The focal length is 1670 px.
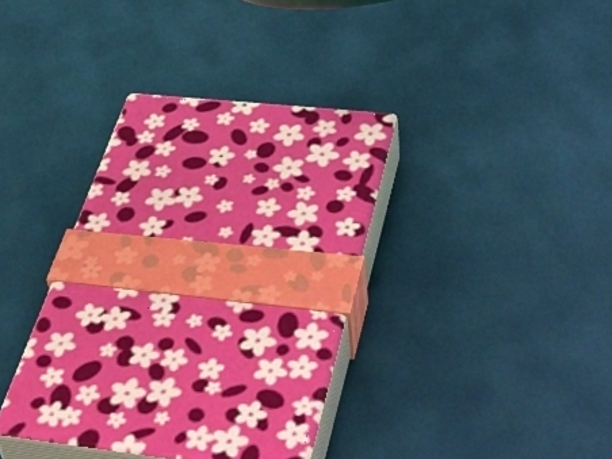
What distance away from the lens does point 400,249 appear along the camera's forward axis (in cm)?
34.6

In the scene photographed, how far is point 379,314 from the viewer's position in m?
0.335

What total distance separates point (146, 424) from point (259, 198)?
5.8 cm

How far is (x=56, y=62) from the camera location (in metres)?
0.393

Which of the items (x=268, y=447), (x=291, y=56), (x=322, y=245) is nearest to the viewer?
(x=268, y=447)

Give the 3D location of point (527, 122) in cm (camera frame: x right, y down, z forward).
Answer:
(4.8, -2.3, 36.8)

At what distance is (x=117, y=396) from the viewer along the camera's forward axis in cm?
30.7

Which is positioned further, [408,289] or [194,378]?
[408,289]

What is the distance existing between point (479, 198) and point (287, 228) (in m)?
0.046

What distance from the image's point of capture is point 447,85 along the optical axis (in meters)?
0.378

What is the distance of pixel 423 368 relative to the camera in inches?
12.79

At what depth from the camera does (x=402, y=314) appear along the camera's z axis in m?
0.334

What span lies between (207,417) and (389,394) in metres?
0.039

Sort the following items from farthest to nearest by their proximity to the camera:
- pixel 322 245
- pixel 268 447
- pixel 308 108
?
pixel 308 108
pixel 322 245
pixel 268 447

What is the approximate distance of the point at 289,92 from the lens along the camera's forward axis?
0.380 metres

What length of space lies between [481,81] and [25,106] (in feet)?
0.342

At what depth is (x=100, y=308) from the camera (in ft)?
1.057

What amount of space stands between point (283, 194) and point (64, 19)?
95 millimetres

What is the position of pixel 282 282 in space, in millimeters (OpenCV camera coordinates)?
(-5, 10, 322)

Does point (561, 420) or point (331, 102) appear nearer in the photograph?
point (561, 420)

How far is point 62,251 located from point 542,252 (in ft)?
0.318

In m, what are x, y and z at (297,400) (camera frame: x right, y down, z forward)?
(-0.002, 0.031, 0.304)

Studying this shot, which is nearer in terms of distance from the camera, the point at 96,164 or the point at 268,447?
the point at 268,447
